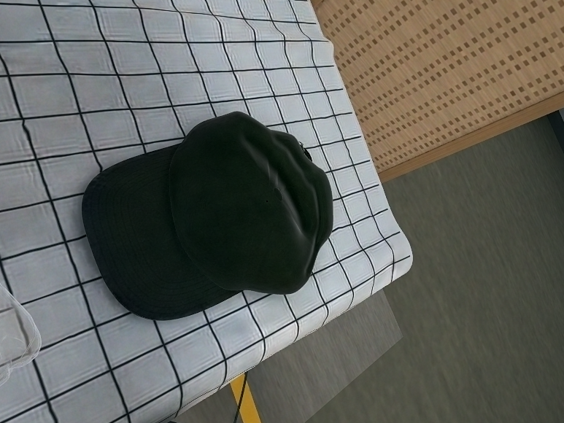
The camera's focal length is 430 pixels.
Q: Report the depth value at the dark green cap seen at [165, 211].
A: roughly 395mm
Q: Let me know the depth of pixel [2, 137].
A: roughly 366mm
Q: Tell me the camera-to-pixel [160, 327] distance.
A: roughly 397mm
